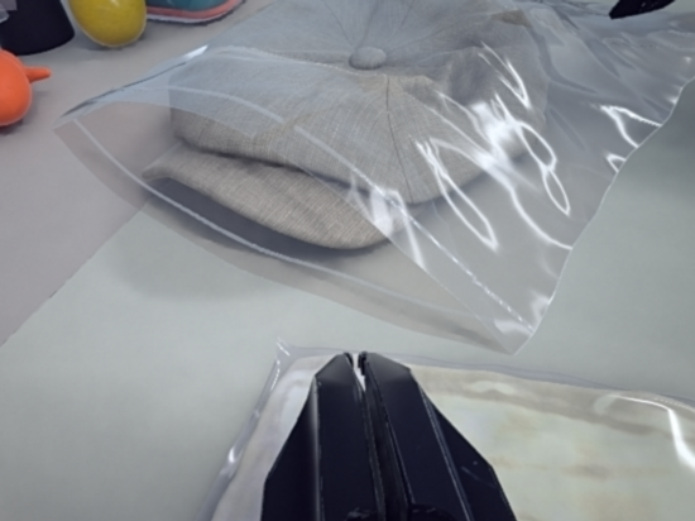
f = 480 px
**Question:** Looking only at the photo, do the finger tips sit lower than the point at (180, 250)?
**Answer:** yes

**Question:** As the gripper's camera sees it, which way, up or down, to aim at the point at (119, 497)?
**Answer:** down

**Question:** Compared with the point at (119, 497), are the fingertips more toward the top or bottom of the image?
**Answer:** top

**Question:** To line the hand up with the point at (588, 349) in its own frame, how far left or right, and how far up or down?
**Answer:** right by 9.3 cm / down by 3.4 cm

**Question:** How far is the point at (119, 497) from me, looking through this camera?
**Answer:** 15.7 cm

